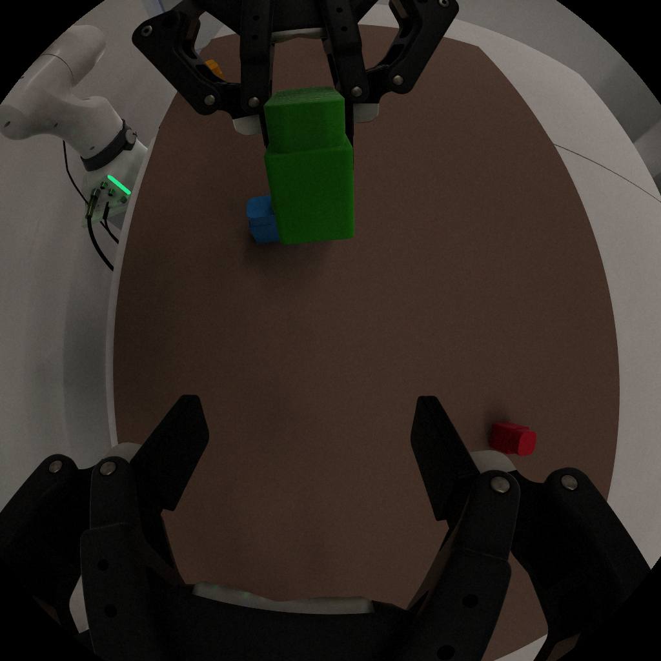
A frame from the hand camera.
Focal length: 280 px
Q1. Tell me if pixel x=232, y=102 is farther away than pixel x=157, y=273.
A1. no

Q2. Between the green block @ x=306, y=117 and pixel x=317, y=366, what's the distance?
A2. 24.4 centimetres

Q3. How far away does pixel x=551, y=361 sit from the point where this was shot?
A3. 29.0 centimetres

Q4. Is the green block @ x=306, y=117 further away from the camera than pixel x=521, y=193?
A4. no

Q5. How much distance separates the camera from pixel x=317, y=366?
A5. 28.8 centimetres

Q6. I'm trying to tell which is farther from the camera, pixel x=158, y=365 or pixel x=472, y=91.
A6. pixel x=472, y=91

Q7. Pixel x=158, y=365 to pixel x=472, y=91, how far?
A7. 74.9 centimetres

